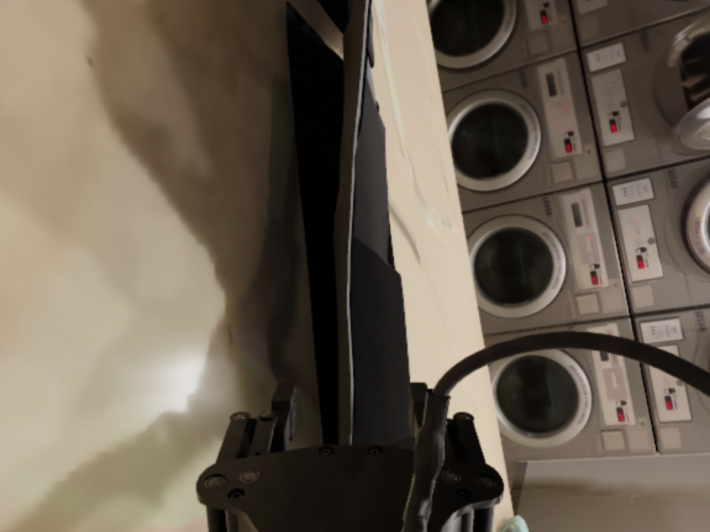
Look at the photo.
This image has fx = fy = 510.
[request] How far back from the lens is the point at (395,415)?
[a] 70.6 centimetres
[b] 37.8 centimetres
[reply] b
[request] How much distance separates the camera from the point at (298,162)?
[a] 56.3 centimetres
[b] 21.4 centimetres
[c] 34.7 centimetres
[reply] c
[request] How far back from the lens is the point at (363,258)?
[a] 36.0 centimetres
[b] 20.6 centimetres
[reply] a
[request] From this vantage point, how far off is the point at (468,519)?
[a] 7.7 centimetres
[b] 25.9 centimetres
[c] 4.2 centimetres
[d] 14.1 centimetres
[reply] d
[request] Distance from the point at (306,224) to the point at (468,519)?
[a] 11.3 centimetres
[b] 22.4 centimetres
[reply] b
[request] In this picture, how far from the camera is the point at (306,224)?
[a] 33.2 centimetres
[b] 62.2 centimetres
[c] 116.2 centimetres
[reply] a
